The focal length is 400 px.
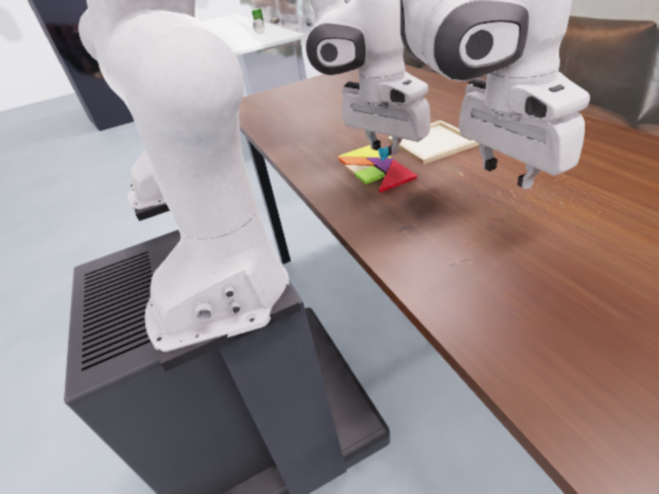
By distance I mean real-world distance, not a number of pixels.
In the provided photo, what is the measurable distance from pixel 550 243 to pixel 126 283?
0.817 meters

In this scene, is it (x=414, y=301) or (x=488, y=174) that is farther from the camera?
(x=488, y=174)

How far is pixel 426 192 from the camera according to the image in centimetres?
80.3

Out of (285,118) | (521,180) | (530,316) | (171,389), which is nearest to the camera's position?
(530,316)

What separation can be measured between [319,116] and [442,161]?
1.550ft

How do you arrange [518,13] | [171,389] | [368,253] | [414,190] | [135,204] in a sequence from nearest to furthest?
[518,13] → [368,253] → [171,389] → [414,190] → [135,204]

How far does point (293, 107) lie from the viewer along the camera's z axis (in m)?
1.316

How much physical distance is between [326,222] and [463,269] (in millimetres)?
279

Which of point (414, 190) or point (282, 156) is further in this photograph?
point (282, 156)

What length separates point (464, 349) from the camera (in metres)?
0.507

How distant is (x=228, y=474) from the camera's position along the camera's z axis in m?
0.945

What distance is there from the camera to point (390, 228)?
28.57 inches

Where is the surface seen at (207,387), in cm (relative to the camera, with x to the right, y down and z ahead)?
(-23.2, 26.7, 76.5)

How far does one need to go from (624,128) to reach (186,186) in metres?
0.951

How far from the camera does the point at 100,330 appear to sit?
0.753 metres

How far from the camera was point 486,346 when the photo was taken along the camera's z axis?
0.506 m

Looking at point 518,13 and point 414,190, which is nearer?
point 518,13

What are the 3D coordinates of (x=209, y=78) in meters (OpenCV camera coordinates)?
(-0.103, -0.145, 0.347)

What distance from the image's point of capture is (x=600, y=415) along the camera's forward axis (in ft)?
1.381

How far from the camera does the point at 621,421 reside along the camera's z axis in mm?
413

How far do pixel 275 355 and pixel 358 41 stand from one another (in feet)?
1.812

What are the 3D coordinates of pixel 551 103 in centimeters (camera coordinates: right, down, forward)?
(27.2, -17.6, 49.3)

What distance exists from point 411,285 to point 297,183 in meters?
0.412
